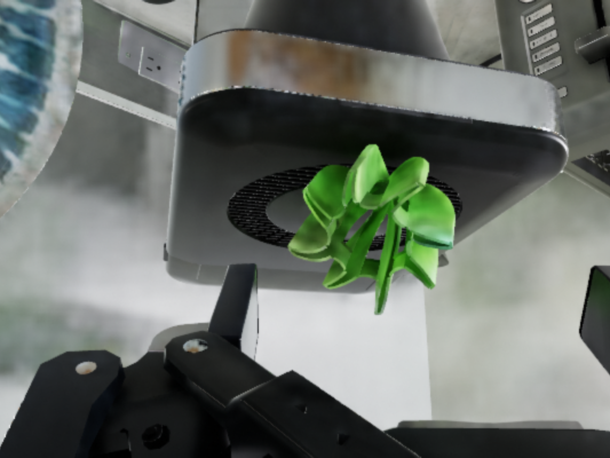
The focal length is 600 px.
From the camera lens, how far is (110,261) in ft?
2.009

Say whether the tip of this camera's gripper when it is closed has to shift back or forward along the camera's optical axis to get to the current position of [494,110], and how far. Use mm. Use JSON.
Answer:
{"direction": "forward", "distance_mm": 76}

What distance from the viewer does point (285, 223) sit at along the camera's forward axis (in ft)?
1.054

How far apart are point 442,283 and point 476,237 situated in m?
0.089

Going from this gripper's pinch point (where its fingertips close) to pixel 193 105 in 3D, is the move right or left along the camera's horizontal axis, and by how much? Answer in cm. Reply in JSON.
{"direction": "left", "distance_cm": 7.2}

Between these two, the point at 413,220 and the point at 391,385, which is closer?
the point at 413,220

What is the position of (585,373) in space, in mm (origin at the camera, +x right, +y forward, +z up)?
(347, 737, -179)

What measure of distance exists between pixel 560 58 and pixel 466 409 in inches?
20.38

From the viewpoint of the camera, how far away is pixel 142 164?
0.666 meters

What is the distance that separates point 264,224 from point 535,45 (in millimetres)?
362

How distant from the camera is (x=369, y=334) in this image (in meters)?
0.841

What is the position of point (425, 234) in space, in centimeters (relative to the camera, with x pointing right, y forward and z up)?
(4.1, 20.2, -0.2)

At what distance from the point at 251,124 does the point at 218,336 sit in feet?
0.423

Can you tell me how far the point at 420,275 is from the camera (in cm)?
22.0

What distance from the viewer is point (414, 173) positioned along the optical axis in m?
0.210

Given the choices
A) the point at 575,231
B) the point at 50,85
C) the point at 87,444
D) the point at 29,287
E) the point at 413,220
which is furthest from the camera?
the point at 575,231

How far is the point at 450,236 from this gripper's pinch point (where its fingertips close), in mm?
43

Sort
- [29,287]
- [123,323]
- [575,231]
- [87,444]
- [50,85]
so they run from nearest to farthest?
[87,444], [50,85], [29,287], [123,323], [575,231]

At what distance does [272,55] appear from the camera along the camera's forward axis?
22.7 cm

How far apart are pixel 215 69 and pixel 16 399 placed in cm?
42.3

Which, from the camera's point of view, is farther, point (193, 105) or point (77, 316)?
point (77, 316)

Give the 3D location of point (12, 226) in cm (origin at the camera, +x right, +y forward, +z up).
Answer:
(-27.1, 55.7, 0.3)

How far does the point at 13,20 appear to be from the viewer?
480 mm

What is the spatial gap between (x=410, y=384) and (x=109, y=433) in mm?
815

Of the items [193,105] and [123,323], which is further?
[123,323]

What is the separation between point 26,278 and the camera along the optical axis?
0.554 meters

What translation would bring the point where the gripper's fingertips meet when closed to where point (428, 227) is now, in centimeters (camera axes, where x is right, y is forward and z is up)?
(1.3, 3.9, 1.4)
